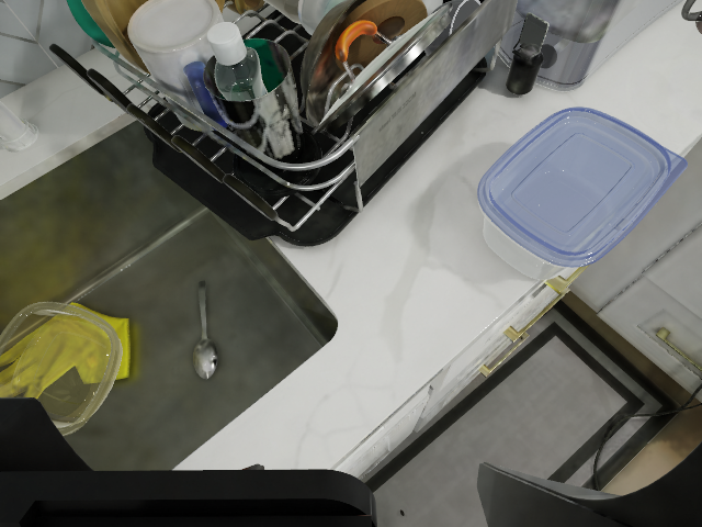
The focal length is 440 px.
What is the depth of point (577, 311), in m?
1.350
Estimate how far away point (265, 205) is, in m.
0.329
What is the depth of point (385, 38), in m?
0.389
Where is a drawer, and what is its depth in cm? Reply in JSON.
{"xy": [669, 333], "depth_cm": 102.9}
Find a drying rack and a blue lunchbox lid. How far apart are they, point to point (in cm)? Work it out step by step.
Drying rack: at (391, 131), depth ≈ 38.0 cm
Blue lunchbox lid: at (556, 187), depth ≈ 37.4 cm
Offset across the image ≈ 15.0 cm
Depth offset = 38.0 − 37.4 = 0.6 cm
Straight-line distance = √(offset across the image² + depth offset²) = √(15.0² + 0.6²) = 15.0 cm
